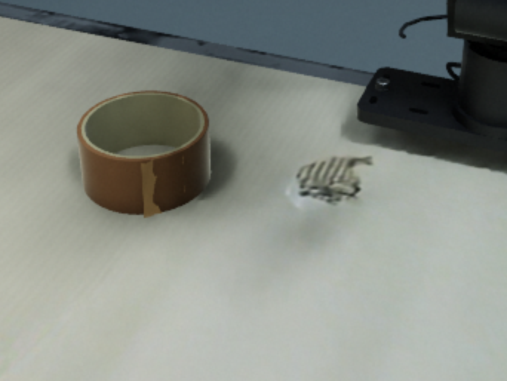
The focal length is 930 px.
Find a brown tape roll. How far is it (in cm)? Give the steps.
Location: (125, 114)
Opposite edges: (80, 157), (210, 150)
Span in the image = sqrt((210 - 80)**2 + (157 - 150)**2) = 130 px
Real span ~ 8.4 cm
Depth = focal length * real span / span in the image = 930 * 8.4 / 130 = 60.1 cm
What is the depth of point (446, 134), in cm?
65.7
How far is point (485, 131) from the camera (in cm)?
64.7
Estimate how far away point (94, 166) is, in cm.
59.6
